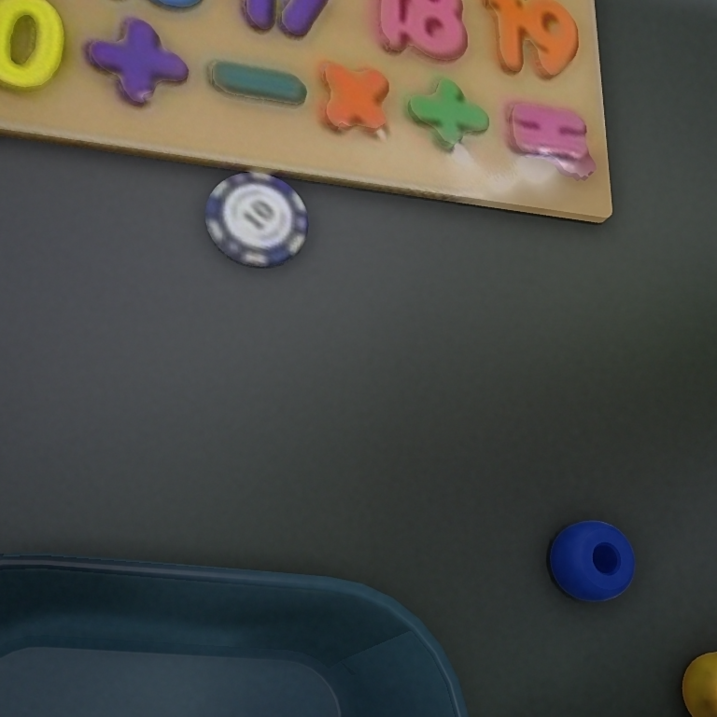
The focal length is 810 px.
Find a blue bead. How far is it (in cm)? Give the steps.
Pixel: (583, 550)
Opposite edges: (550, 561), (634, 561)
Size in the image = 634 - 550 = 84 px
Actual size ≈ 2.9 cm
Distance from the camera = focal length × actual size / size in the image = 810 × 2.9 / 84 = 28.0 cm
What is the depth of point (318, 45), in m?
0.34
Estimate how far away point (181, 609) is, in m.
0.23
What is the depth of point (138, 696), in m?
0.25
